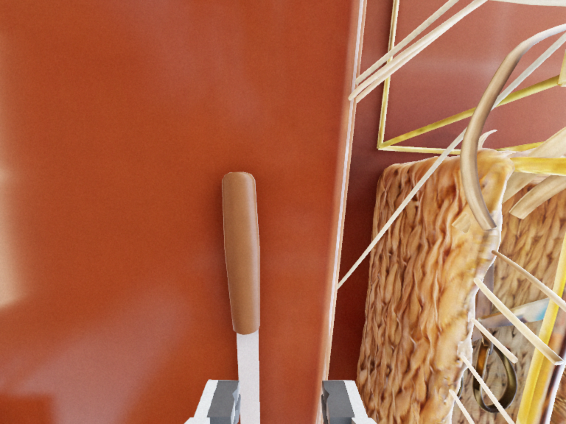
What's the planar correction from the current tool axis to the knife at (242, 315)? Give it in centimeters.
Go 2.0 cm left and 2.8 cm up.

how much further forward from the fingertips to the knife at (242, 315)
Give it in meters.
That'd be 0.015 m.

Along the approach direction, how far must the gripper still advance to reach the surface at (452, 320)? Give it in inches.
1.3 in.

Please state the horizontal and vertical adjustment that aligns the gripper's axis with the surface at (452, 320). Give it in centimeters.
Move 10.7 cm right and 1.2 cm up.

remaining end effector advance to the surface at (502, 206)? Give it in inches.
5.9 in.

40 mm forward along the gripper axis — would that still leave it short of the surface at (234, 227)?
No

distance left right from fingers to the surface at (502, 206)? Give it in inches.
That's 9.9 in right.

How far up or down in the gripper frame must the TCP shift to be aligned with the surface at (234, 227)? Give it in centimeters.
Move the gripper 7.6 cm up.

